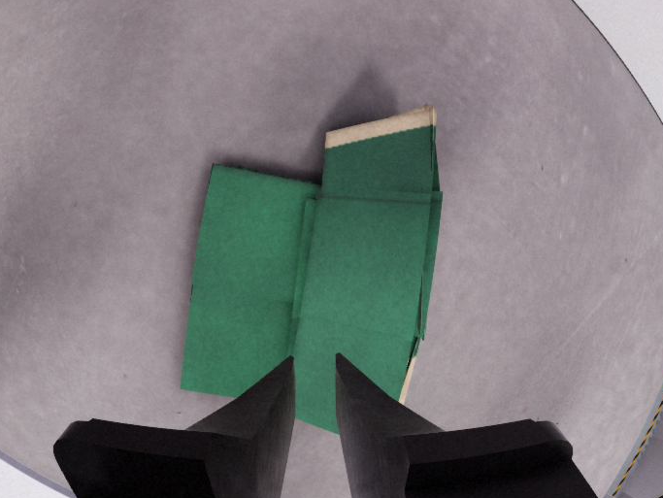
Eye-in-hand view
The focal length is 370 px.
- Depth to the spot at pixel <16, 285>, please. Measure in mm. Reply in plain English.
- Relative to the camera, the spot at pixel <16, 285> sits at a depth of 214 mm.
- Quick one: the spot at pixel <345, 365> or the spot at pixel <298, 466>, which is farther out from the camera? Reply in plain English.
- Checking the spot at pixel <298, 466> against the spot at pixel <345, 365>, the farther from the camera turns out to be the spot at pixel <298, 466>.
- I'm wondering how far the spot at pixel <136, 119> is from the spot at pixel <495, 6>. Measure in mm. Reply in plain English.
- The actual distance between the spot at pixel <495, 6> and the spot at pixel <136, 119> is close to 372 mm.
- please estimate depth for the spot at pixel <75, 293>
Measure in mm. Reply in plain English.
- The photo places the spot at pixel <75, 293> at a depth of 230 mm.
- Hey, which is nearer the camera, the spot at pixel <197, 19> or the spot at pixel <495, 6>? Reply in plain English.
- In the depth comparison of the spot at pixel <197, 19> and the spot at pixel <495, 6>, the closer one is the spot at pixel <197, 19>.
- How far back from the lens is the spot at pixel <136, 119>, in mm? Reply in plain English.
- The photo places the spot at pixel <136, 119> at a depth of 234 mm.
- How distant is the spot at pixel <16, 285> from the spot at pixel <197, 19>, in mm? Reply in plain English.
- From the spot at pixel <197, 19> to the spot at pixel <16, 285> it is 254 mm.
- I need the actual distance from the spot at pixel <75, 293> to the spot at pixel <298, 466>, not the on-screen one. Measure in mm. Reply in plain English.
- The spot at pixel <75, 293> and the spot at pixel <298, 466> sit about 237 mm from each other.
